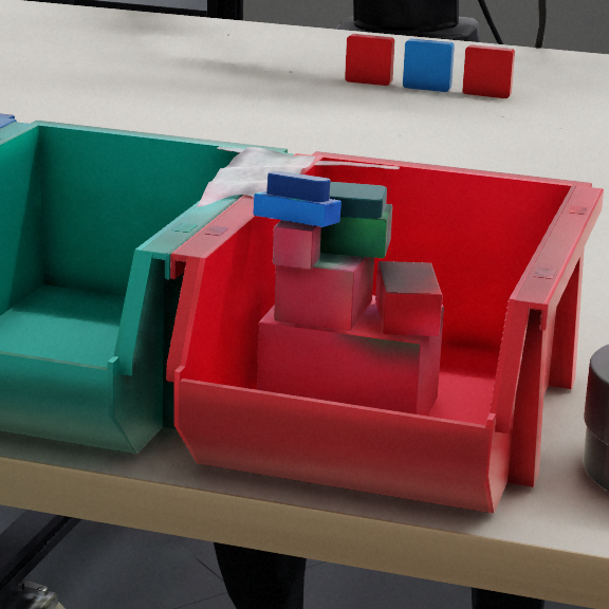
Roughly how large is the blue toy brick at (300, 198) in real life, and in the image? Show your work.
Real size: about 2.9 cm
Edges: (258, 192), (341, 205)
Size in pixels = sqrt((341 - 258)^2 + (205 - 192)^2) = 84 px
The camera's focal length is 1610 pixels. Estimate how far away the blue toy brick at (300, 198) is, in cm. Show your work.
Distance = focal length * real size / size in pixels = 1610 * 2.9 / 84 = 55.6 cm
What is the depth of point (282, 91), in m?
1.077
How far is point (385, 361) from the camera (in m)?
0.554
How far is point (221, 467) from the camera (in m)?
0.546
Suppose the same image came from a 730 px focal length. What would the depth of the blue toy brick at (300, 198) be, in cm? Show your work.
Distance = focal length * real size / size in pixels = 730 * 2.9 / 84 = 25.2 cm
